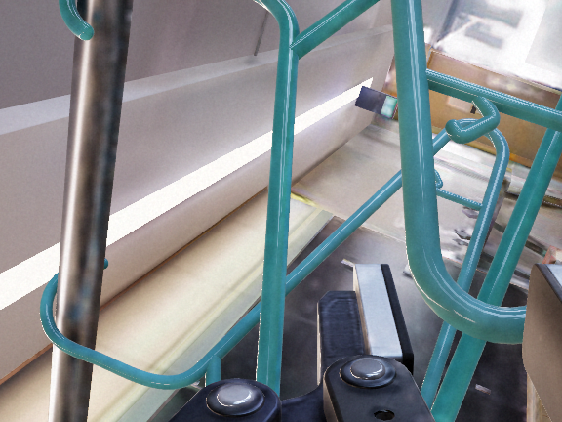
Measure how far pixel (107,88) and the green coat hanger located at (502,331) are from each other.
Options: 555 mm | 60 mm | 127 mm | 265 mm
265 mm
Looking at this photo, what's the depth of pixel (230,336)?
Options: 223 mm | 479 mm | 2215 mm | 1030 mm
479 mm
In this image, is the green coat hanger located at (502,331) over 150 mm away from the camera?
Options: No | Yes
Yes
Depth to pixel (478,107), please.
Options: 46 mm | 223 mm | 102 mm | 21 mm
223 mm
Can you tell how far pixel (419,283) is from the camera?
Options: 202 mm | 75 mm | 45 mm | 123 mm
202 mm
